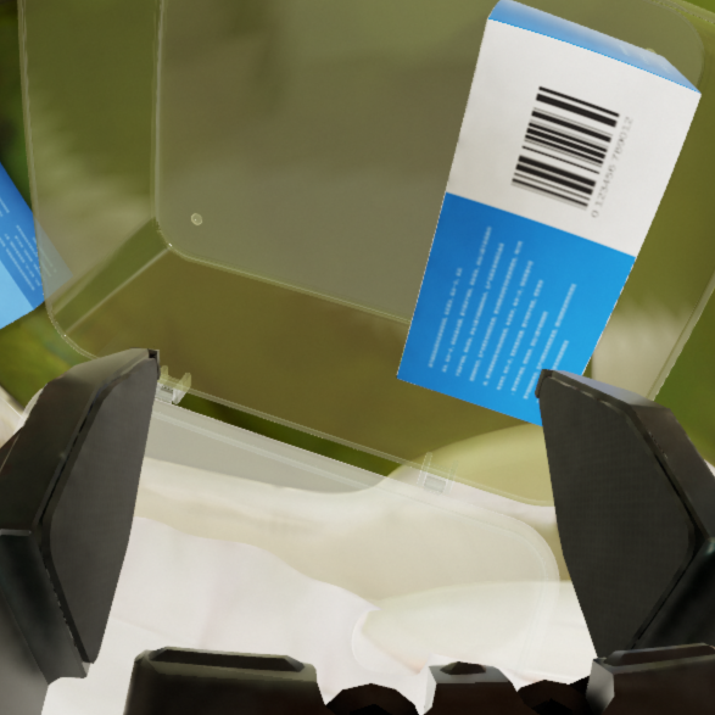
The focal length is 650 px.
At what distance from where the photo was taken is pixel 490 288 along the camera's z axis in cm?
19.9

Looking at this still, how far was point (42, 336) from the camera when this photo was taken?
0.38 meters

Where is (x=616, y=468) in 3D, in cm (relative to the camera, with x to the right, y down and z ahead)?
(3.5, 1.4, 8.2)

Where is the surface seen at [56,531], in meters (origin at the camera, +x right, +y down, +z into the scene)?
(-0.031, 0.018, 0.059)

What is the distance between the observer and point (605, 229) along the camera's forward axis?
6.94 inches

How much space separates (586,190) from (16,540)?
0.543ft

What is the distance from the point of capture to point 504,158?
174 millimetres

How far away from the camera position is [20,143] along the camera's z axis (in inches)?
11.82

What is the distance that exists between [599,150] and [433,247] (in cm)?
5.9

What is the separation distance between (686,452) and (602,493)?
0.01 meters

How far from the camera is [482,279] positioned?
19.8cm

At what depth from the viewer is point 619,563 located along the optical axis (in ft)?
0.25

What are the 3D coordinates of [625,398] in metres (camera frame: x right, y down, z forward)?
(0.038, 0.005, 0.087)

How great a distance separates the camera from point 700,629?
6.5 cm

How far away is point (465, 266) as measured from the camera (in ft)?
0.65
